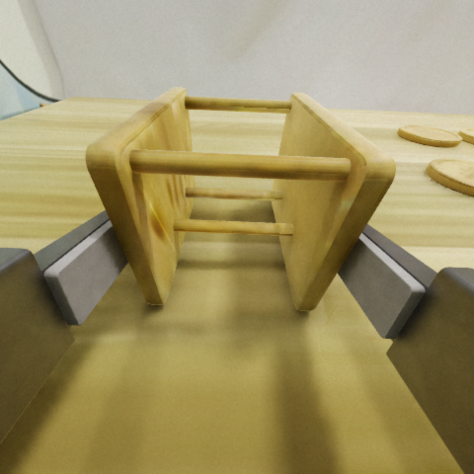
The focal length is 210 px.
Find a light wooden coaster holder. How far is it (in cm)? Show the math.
Location: (336, 168)
Opposite edges: (98, 193), (378, 204)
Span in the image = sqrt((378 - 98)^2 + (204 - 193)^2) = 280 px
True span: about 7.5 cm
Distance = focal length * true span / span in the image = 210 * 7.5 / 280 = 5.6 cm
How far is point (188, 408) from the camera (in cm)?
7.2
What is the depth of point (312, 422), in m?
0.070
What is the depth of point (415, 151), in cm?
27.1
